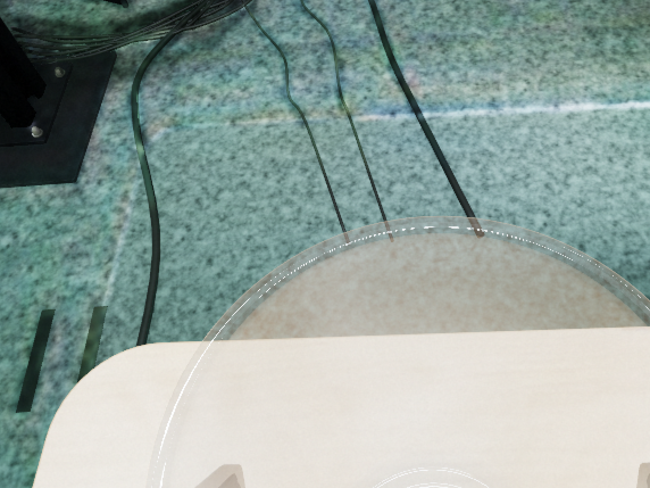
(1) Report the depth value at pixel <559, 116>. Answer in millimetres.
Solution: It's 1160 millimetres away.
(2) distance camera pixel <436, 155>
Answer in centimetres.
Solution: 114.3 centimetres from the camera.
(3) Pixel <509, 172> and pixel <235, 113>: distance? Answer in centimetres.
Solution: Close to 50.9 centimetres.
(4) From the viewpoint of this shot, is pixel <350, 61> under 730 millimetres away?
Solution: no
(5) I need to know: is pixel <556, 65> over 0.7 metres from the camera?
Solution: yes
